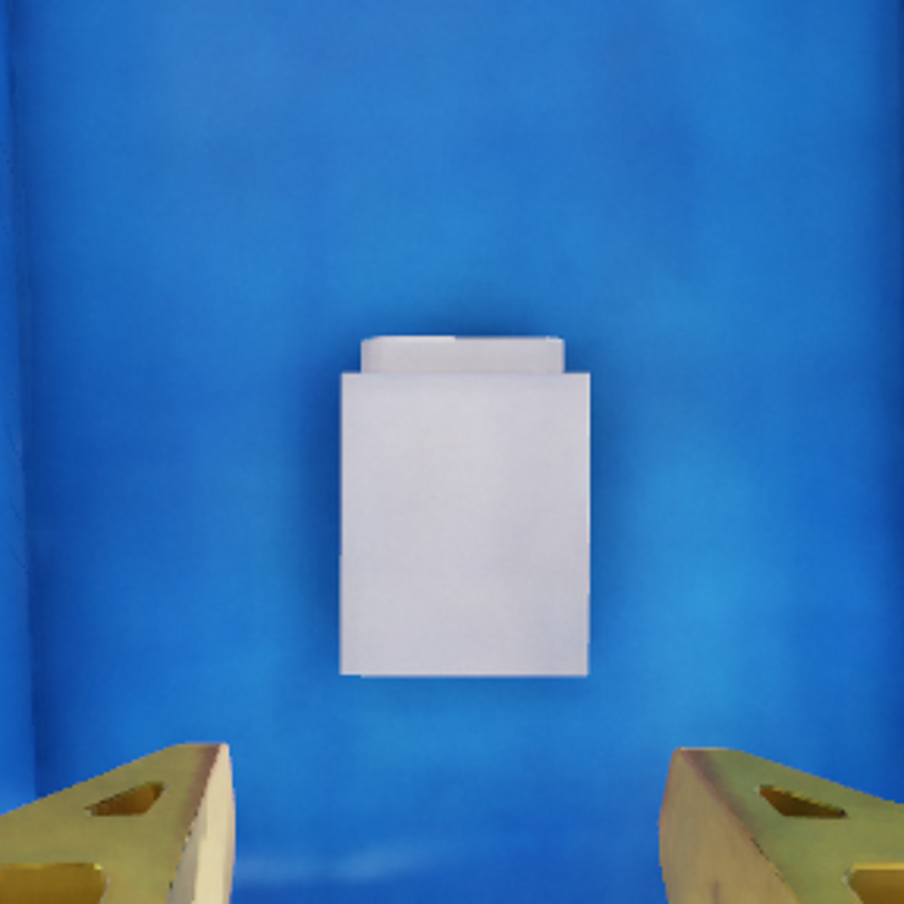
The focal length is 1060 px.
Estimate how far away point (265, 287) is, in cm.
14.9
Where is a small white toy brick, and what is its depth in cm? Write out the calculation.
Location: (475, 431)
Endpoints: (466, 339), (466, 674)
Apparent span = 674 − 339 = 335 px
Physical span ≈ 4.3 cm
Depth = focal length × physical span / apparent span = 1060 × 4.3 / 335 = 13.6 cm
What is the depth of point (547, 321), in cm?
14.9
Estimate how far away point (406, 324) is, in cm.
14.9
